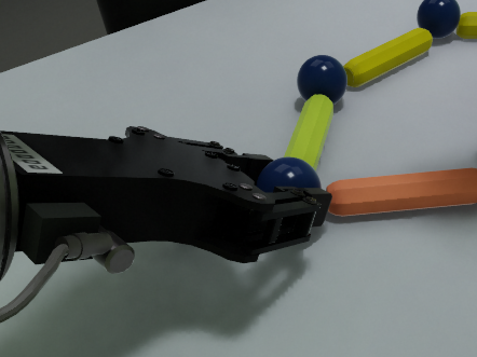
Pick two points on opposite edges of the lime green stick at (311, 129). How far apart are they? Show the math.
True size ≈ 1.9 cm
Opposite edges: (296, 124), (326, 135)
Apparent size = √((326 - 296)² + (135 - 124)²) = 32 px
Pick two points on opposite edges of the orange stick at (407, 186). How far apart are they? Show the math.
True size ≈ 1.9 cm
Opposite edges: (406, 173), (409, 210)
Apparent size = √((409 - 406)² + (210 - 173)²) = 37 px
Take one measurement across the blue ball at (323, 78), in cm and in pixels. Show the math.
True size ≈ 3.2 cm
Opposite edges: (297, 75), (347, 81)
Apparent size = √((347 - 297)² + (81 - 75)²) = 50 px
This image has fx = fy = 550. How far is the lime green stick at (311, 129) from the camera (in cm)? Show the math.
Distance from the camera = focal length · true size / apparent size = 550 · 1.9 / 32 = 32.7 cm
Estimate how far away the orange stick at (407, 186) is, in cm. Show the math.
Distance from the camera = focal length · true size / apparent size = 550 · 1.9 / 37 = 28.2 cm
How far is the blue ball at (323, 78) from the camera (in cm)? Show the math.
Distance from the camera = focal length · true size / apparent size = 550 · 3.2 / 50 = 35.2 cm
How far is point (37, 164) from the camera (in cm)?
16.7
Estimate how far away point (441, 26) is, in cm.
42.2
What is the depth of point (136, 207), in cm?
19.1
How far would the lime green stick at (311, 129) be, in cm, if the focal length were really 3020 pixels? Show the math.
Distance from the camera = focal length · true size / apparent size = 3020 · 1.9 / 32 = 179.3 cm
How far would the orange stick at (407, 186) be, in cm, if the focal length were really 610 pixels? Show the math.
Distance from the camera = focal length · true size / apparent size = 610 · 1.9 / 37 = 31.3 cm
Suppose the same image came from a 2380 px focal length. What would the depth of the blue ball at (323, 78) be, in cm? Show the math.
Distance from the camera = focal length · true size / apparent size = 2380 · 3.2 / 50 = 152.3 cm
